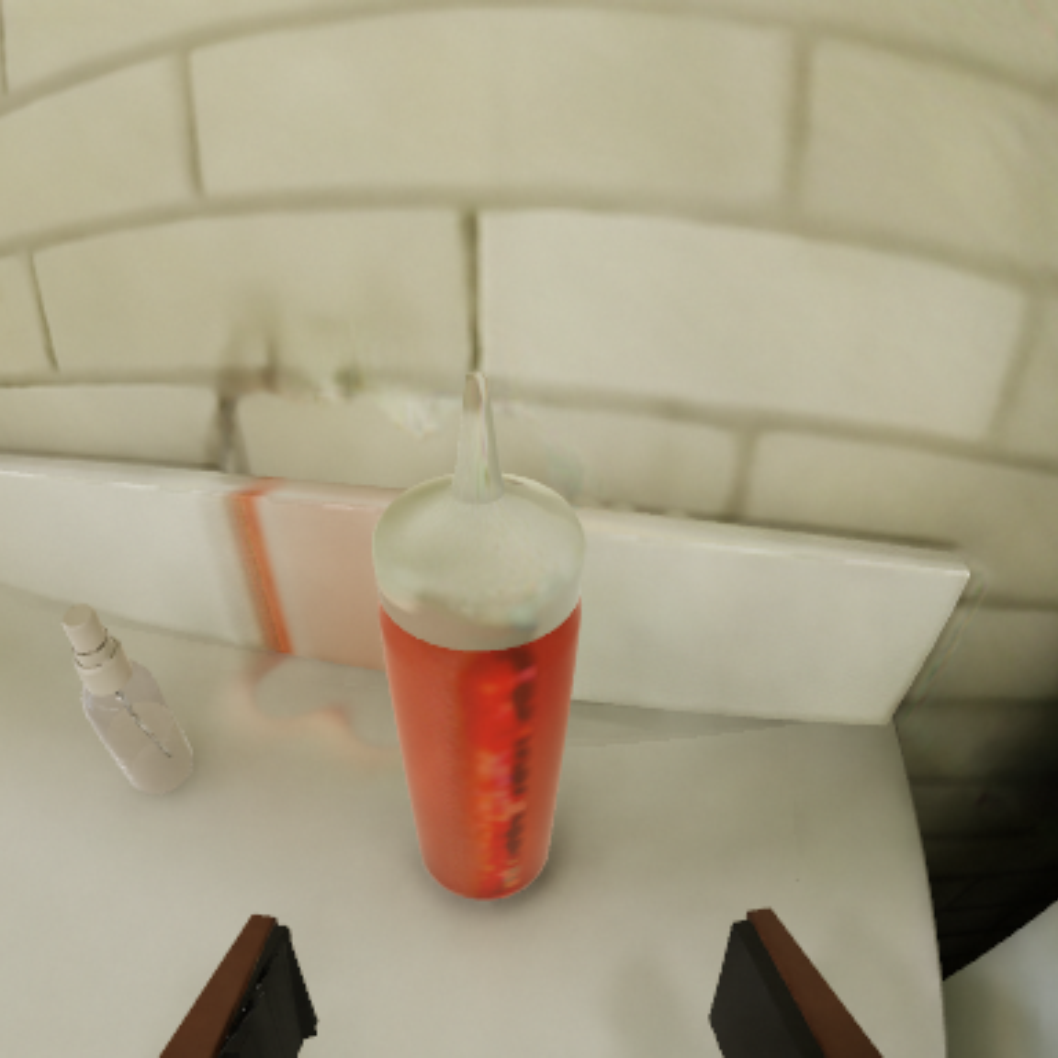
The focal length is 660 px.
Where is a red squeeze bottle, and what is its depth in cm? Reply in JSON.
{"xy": [453, 734], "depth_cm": 15.6}
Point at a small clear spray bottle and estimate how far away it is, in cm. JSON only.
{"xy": [155, 734], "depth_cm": 23.6}
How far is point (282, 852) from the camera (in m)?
0.237
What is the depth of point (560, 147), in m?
0.186
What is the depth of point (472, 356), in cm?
23.6
